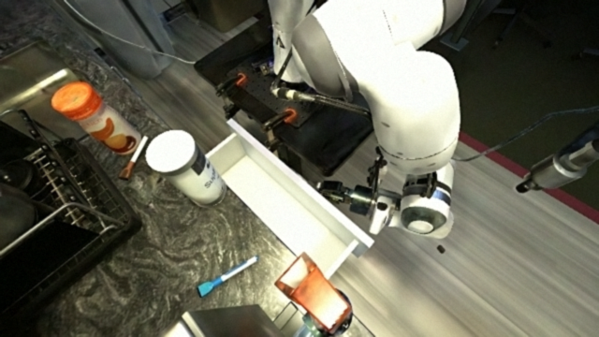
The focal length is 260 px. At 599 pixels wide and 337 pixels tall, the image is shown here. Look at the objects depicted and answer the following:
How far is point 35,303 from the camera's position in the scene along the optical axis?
1.472ft

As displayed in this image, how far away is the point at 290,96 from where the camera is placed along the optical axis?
1.111 ft

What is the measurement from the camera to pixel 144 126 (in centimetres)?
66.2

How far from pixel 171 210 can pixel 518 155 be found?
1.828 metres

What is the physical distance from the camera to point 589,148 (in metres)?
0.188

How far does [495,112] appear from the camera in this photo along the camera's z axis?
1.647 m

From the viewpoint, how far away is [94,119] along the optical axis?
0.516m

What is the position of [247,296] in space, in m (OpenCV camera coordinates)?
(-0.095, 0.235, 0.470)

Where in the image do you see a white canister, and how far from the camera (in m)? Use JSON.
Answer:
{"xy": [193, 180], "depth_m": 0.441}

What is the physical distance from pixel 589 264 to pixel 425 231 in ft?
4.349

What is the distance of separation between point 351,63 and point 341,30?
0.037 meters

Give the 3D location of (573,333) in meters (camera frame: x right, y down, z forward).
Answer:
(1.174, 0.708, 1.097)

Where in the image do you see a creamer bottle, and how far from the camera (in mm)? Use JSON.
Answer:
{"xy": [109, 132], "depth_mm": 549}

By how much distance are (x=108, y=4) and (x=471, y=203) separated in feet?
7.530

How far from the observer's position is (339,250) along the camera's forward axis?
67.8 centimetres

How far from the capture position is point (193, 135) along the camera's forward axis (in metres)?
1.678

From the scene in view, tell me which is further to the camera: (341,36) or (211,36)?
(211,36)

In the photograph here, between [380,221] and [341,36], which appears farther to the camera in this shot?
[380,221]
